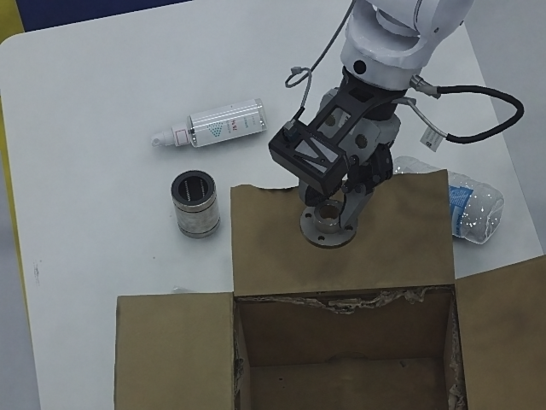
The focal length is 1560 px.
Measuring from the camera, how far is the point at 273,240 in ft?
5.287

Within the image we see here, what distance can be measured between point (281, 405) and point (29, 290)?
13.07 inches

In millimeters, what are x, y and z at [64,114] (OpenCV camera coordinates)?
(-260, -112, 1948)

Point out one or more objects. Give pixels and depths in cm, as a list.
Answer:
- spray bottle (252, 118): 188.4 cm
- metal cylinder linear bearing (188, 191): 182.5 cm

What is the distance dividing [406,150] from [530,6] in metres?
1.105

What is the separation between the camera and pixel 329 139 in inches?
54.61

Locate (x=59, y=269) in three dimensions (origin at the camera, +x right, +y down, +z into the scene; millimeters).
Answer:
(-250, 75, 1825)

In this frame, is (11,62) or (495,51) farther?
(495,51)

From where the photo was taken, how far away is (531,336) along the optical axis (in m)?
1.520

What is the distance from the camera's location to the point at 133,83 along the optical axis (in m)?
1.968

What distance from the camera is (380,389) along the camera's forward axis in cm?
171.0

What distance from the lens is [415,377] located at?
67.54 inches

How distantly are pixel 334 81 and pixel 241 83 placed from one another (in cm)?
11.8

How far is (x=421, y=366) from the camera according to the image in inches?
67.81

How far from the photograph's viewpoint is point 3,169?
9.067ft

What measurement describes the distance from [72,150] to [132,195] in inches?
4.09

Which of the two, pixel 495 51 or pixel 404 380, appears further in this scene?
pixel 495 51

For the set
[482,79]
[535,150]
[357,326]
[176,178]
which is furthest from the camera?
[535,150]
